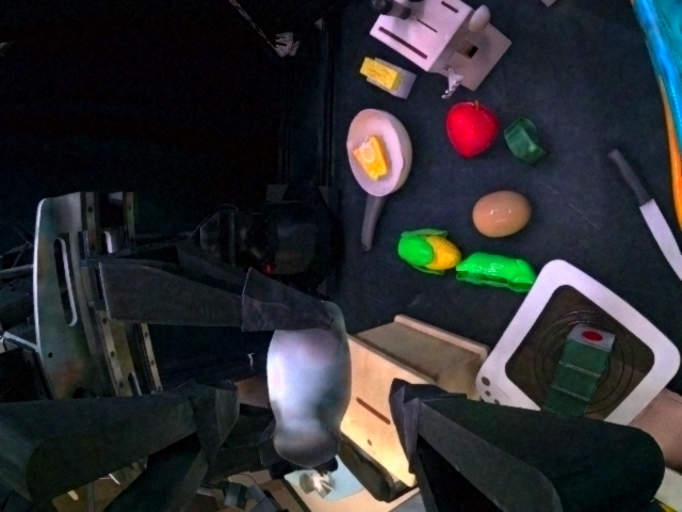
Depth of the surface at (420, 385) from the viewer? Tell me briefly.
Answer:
Around 8.1 cm.
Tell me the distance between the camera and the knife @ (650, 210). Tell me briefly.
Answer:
Around 16.9 cm.
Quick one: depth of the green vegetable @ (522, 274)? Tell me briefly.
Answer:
About 26.2 cm from the camera.
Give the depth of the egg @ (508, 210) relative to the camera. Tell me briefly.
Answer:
I'd estimate 25.5 cm.
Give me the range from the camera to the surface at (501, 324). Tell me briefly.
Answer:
It's roughly 31.1 cm from the lens.
